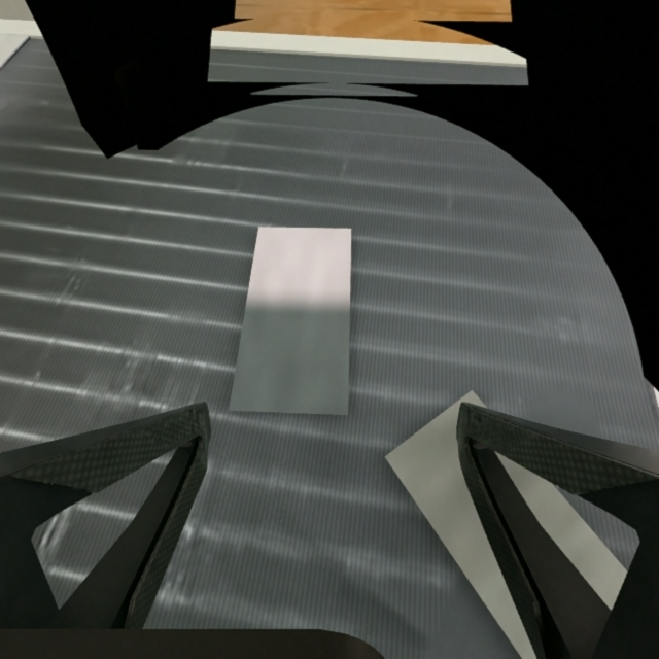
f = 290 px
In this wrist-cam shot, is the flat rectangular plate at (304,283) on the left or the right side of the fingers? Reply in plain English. Should be left.
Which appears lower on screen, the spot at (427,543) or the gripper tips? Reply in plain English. The spot at (427,543) is lower in the 2D image.
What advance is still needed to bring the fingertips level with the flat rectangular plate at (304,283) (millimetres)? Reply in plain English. About 69 millimeters.
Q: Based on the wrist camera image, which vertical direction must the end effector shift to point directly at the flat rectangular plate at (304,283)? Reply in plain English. I'd say up.
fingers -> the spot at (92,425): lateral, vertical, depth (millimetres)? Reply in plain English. 110 millimeters left, 22 millimeters down and 28 millimeters forward, relative to the hand.
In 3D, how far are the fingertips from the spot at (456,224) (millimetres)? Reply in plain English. Distance is 139 millimeters.
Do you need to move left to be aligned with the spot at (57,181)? Yes
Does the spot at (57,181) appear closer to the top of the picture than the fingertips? Yes.
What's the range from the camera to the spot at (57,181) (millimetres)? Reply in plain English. The spot at (57,181) sits about 193 millimeters away.
